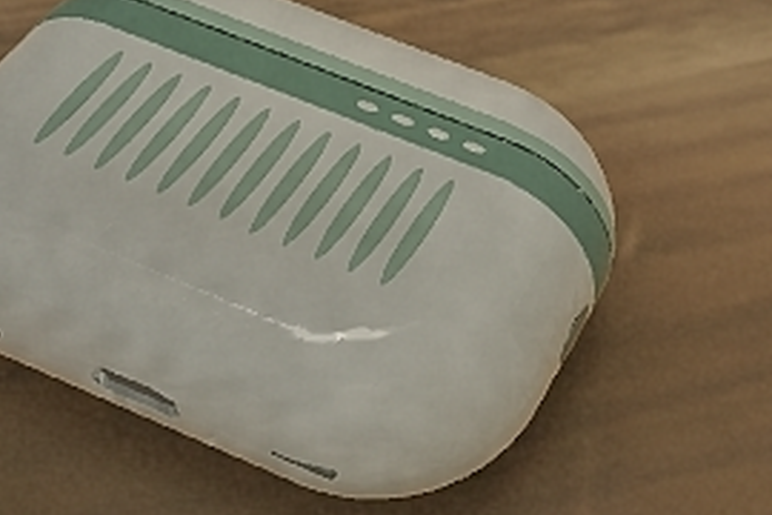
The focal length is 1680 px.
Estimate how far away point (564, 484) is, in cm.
15.2
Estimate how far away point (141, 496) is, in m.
0.146
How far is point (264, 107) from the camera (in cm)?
14.9
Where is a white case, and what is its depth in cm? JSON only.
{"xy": [301, 316], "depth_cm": 13.5}
